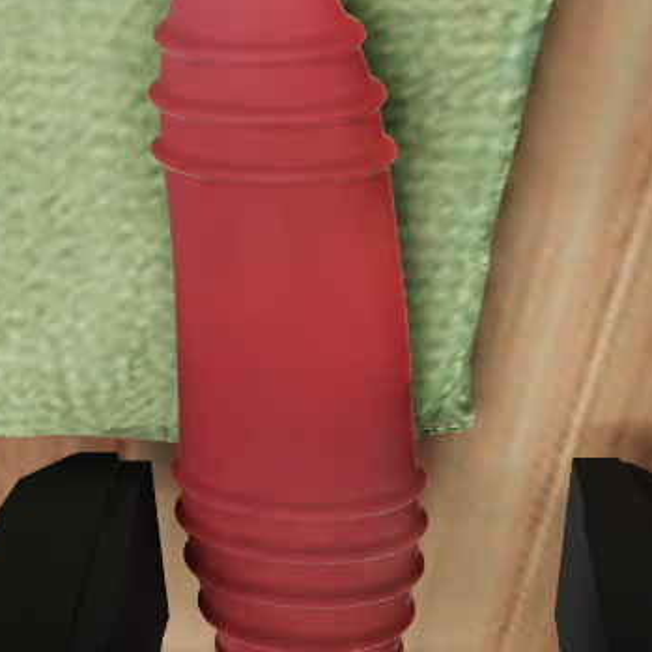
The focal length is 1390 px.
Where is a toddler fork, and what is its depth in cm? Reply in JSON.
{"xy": [262, 535], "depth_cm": 13.0}
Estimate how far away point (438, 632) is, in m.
0.168
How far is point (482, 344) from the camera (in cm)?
14.3
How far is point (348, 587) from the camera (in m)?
0.132
